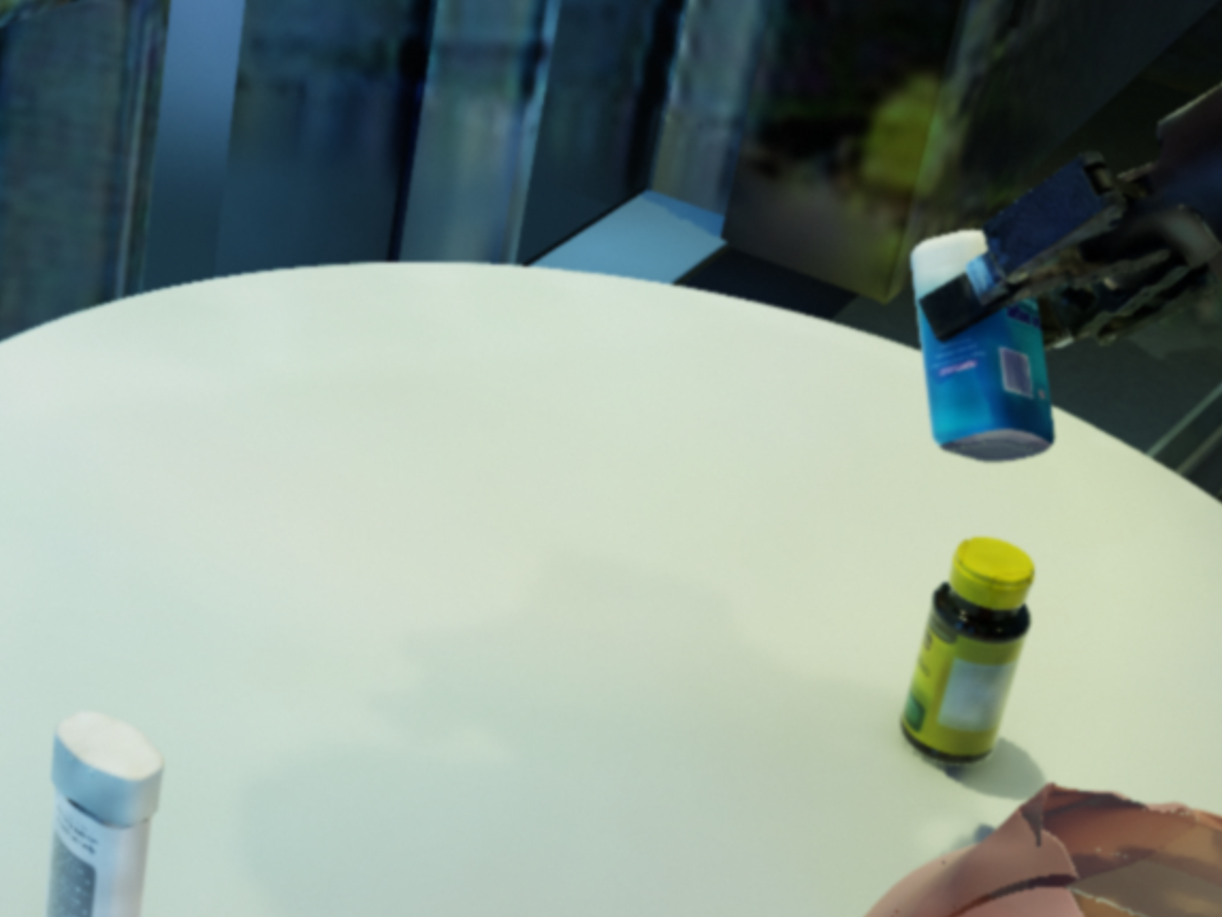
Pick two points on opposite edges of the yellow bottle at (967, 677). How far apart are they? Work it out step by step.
Real size ≈ 4.9 cm
Edges: (915, 663), (1010, 690)
Size in the image = √((1010 − 915)² + (690 − 663)²) = 99 px
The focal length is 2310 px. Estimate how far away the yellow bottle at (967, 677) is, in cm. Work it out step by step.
Distance = focal length × real size ÷ size in the image = 2310 × 4.9 ÷ 99 = 114.3 cm
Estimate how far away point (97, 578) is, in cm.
119.6
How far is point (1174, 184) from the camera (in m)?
0.958
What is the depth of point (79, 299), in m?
2.577
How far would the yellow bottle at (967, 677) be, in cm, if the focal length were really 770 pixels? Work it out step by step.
Distance = focal length × real size ÷ size in the image = 770 × 4.9 ÷ 99 = 38.1 cm
